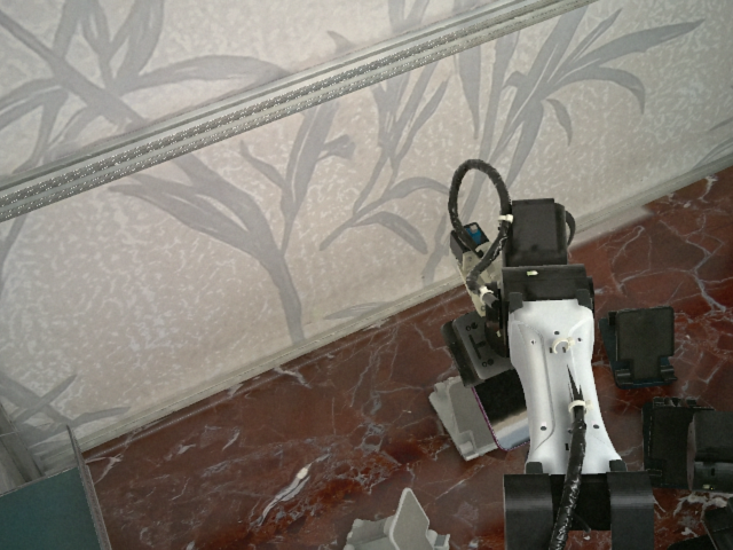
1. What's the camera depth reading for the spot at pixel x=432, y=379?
It's roughly 1.27m from the lens.
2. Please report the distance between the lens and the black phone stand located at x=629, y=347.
The black phone stand located at x=629, y=347 sits about 1.20m away.
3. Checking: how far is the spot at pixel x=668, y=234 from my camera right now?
It's roughly 1.42m from the lens.
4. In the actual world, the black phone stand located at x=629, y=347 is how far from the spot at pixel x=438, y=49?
Around 0.42m, point to point.
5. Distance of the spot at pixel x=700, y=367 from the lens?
1.24m or so.
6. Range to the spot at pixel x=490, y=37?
Looks like 1.16m.
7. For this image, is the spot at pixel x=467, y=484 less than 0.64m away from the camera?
nope
